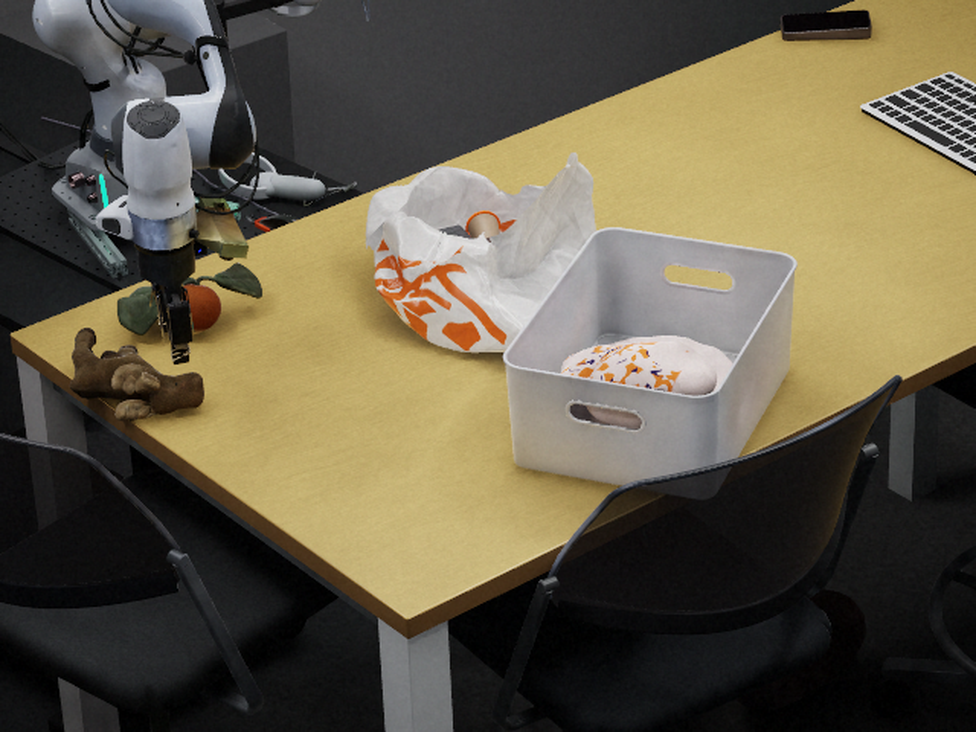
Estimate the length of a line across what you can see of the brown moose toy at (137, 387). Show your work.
Physical span ≈ 17.7 cm
Edge pixels: (71, 359), (186, 408)
Apparent span = √((186 - 71)² + (408 - 359)²) = 125 px
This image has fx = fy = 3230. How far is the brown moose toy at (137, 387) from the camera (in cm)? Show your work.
Depth = focal length · physical span / apparent span = 3230 · 17.7 / 125 = 457.4 cm
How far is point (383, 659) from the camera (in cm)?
400.9
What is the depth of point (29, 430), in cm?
461.7
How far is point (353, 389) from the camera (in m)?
4.384
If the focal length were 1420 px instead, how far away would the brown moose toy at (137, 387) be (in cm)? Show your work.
Depth = focal length · physical span / apparent span = 1420 · 17.7 / 125 = 201.1 cm
